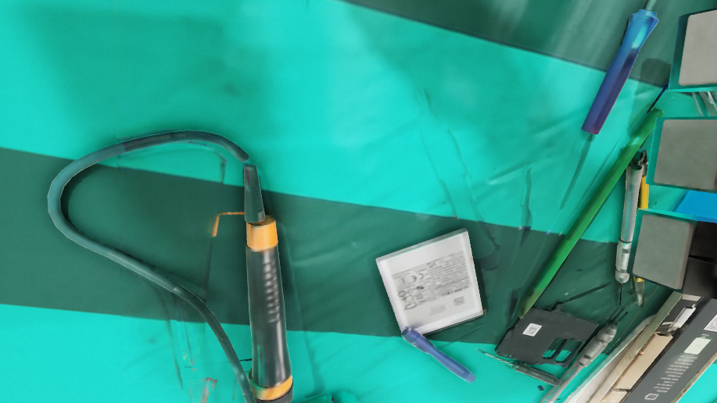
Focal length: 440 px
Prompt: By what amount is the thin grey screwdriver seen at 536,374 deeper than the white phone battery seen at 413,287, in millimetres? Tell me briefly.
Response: By about 58mm.

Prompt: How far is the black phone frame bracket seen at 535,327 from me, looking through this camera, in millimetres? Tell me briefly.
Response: 292mm, roughly.

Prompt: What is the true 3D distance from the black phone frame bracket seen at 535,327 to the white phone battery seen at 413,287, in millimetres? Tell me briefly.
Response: Best guess: 99mm.

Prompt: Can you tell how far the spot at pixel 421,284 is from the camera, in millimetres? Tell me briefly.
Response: Somewhere near 254mm.

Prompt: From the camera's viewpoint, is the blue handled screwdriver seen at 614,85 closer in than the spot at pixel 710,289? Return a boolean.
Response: False

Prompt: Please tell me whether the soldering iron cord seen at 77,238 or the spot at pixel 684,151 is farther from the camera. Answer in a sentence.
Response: The soldering iron cord seen at 77,238 is the farther one.

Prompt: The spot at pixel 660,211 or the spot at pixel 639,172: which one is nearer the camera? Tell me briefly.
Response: The spot at pixel 660,211, by the look of it.

